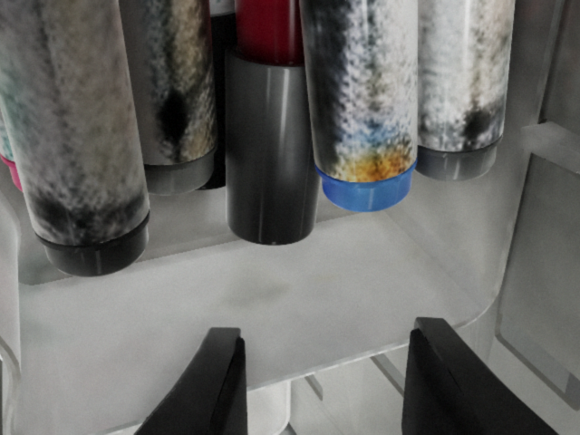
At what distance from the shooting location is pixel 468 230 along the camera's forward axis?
0.132 meters

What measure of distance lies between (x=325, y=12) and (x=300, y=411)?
188 millimetres

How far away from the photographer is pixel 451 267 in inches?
5.42

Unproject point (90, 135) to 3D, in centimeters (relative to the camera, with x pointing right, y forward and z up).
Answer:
(-2.2, 7.8, 0.9)

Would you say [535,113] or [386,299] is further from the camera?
[386,299]

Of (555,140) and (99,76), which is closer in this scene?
(99,76)

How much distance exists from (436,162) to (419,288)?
0.136 feet

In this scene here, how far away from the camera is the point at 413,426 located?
9.1cm

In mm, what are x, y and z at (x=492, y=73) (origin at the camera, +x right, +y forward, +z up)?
(27, 94, 19)

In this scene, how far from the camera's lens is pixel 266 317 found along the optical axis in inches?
5.09

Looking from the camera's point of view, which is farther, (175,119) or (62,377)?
(62,377)

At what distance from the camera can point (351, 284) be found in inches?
5.42

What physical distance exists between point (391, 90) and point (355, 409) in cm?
13.5

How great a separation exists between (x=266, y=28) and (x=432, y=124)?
0.087 feet

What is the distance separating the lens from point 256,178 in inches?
4.18

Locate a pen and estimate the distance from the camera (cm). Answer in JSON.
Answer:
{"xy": [348, 53], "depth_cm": 8.5}

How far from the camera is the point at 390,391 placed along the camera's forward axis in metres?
0.181

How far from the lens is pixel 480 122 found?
0.319ft
